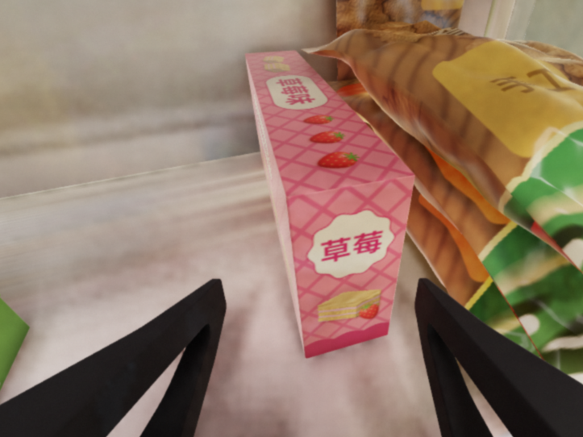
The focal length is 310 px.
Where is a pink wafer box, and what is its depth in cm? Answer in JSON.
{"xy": [348, 209], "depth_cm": 9.4}
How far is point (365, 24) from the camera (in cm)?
24.3
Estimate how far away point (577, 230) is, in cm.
7.2
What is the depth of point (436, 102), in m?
0.113
